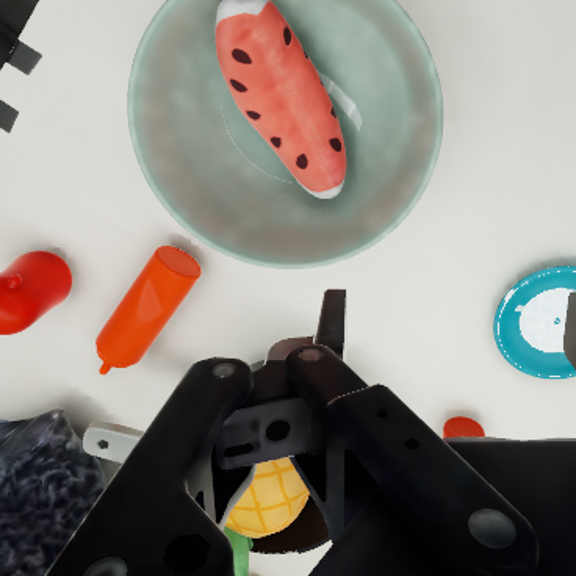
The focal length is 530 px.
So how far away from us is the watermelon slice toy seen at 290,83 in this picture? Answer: 288 millimeters
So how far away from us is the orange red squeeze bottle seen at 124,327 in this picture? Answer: 398 millimeters
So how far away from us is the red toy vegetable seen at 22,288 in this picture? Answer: 378 millimeters
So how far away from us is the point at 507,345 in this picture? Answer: 402 millimeters
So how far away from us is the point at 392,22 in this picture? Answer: 253 millimeters
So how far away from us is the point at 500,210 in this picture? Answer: 364 millimeters
